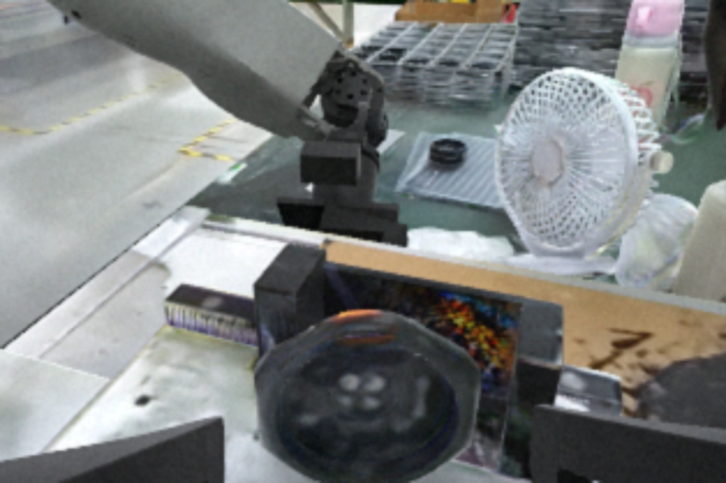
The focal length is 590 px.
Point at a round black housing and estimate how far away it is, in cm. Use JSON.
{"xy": [387, 398], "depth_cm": 14.6}
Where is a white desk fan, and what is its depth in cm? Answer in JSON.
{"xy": [567, 135], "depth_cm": 47.9}
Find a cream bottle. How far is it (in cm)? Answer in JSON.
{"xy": [648, 31], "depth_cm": 78.2}
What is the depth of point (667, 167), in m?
0.43
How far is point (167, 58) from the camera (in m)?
0.56
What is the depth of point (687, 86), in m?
1.03
